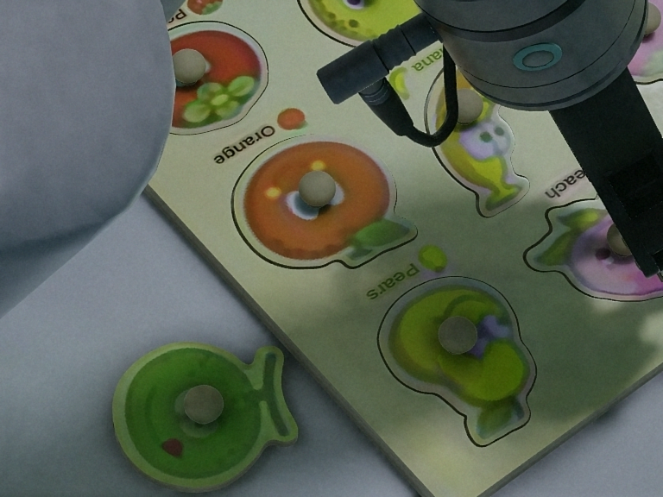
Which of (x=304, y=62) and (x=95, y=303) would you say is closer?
(x=95, y=303)

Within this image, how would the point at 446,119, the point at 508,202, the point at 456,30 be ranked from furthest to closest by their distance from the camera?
the point at 508,202
the point at 446,119
the point at 456,30

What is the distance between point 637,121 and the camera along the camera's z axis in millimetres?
648

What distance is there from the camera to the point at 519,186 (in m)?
0.789

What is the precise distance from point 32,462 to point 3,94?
466 mm

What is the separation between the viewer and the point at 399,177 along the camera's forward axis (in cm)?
78.9

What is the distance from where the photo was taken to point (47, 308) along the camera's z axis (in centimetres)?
76.0

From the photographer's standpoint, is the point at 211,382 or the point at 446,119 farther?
the point at 211,382

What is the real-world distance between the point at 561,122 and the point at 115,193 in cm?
36.2

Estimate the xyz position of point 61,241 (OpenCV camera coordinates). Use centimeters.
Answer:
(-3.3, -0.1, 27.7)

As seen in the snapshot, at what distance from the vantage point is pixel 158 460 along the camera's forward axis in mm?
726

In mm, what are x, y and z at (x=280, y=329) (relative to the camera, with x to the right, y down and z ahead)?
(-17, 27, 751)

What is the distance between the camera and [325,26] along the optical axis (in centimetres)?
82.4

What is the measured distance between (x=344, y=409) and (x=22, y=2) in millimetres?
472

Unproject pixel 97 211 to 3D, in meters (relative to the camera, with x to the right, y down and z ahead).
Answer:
(-0.029, -0.005, 0.281)

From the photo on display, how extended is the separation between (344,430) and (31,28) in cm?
47.1

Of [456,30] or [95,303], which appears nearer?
[456,30]

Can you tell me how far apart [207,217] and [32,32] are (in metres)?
0.495

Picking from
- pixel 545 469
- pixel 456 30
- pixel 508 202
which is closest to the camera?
pixel 456 30

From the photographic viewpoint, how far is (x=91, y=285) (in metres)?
0.766

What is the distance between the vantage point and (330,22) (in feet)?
2.706

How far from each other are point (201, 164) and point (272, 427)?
10.5 centimetres

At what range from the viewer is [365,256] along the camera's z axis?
76.9 cm
